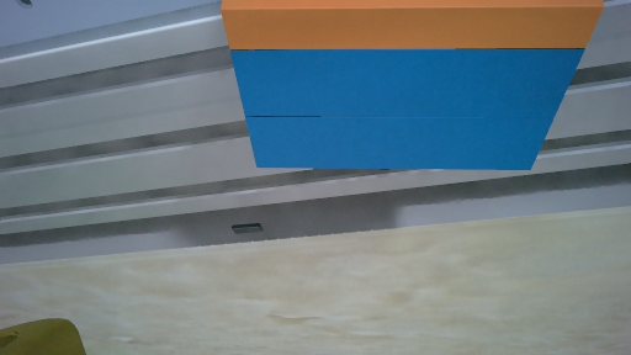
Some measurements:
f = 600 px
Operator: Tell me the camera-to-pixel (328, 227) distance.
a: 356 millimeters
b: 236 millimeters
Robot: b
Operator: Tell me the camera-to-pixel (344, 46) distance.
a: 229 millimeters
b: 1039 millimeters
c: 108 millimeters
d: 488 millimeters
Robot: c
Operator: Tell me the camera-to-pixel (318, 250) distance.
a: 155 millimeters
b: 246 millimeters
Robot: b
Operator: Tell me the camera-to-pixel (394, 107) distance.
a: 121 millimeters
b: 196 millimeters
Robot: a
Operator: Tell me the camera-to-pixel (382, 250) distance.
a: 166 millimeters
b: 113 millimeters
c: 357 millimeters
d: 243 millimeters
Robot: d
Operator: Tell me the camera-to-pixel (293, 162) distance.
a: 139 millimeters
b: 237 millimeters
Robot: a
